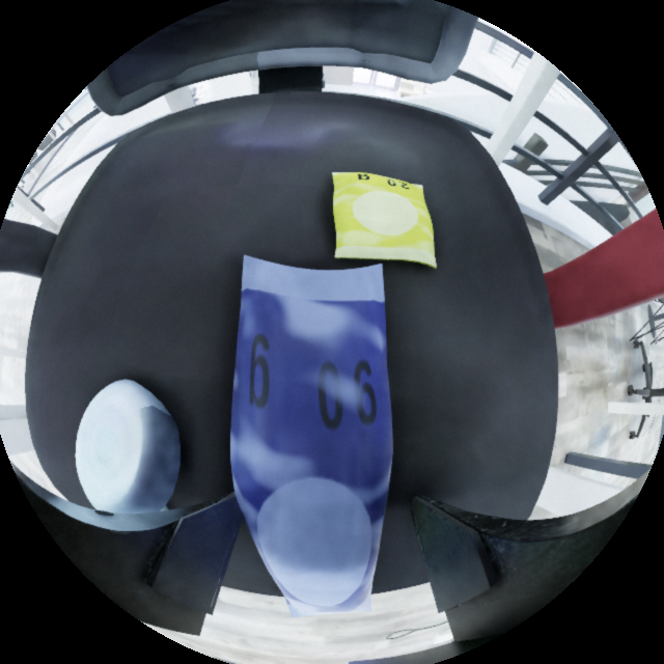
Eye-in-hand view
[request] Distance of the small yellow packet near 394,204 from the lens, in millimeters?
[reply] Roughly 124 millimeters from the viewpoint.
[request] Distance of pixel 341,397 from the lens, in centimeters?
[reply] About 7.9 centimeters.
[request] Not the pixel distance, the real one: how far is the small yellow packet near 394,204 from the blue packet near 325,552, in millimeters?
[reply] Roughly 179 millimeters.
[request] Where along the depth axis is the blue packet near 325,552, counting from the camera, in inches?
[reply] It's about 2.7 inches away.
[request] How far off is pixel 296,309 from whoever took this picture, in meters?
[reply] Pixel 296,309 sits about 0.087 meters away.
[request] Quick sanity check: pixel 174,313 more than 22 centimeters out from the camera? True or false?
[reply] False
